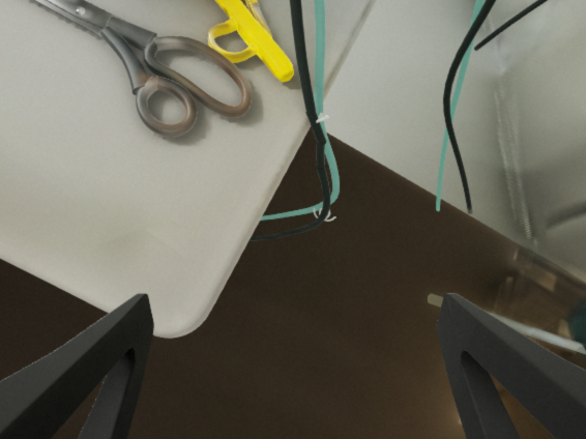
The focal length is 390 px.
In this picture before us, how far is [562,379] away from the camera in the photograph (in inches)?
2.79

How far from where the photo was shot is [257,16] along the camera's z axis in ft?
0.99

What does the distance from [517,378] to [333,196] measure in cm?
35.4

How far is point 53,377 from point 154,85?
0.802 ft

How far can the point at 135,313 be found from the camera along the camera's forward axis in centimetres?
10.1

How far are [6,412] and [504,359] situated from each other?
3.56 inches

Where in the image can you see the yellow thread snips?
(254, 31)

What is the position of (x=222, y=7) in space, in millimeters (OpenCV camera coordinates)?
(-59, -174, 300)

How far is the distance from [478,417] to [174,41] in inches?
11.36

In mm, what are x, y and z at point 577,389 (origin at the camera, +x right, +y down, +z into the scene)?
(46, 27, 68)

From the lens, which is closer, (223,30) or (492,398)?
(492,398)

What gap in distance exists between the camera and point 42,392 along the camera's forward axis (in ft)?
0.21

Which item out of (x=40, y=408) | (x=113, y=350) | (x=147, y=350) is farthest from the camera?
(x=147, y=350)

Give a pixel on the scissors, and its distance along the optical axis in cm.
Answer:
(63,1), 26.1 cm

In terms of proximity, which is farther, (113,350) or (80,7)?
(80,7)

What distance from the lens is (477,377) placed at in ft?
0.33

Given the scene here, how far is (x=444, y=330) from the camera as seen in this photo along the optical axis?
0.11m

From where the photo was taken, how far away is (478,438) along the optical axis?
95 millimetres

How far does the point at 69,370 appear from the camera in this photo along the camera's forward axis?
72 millimetres
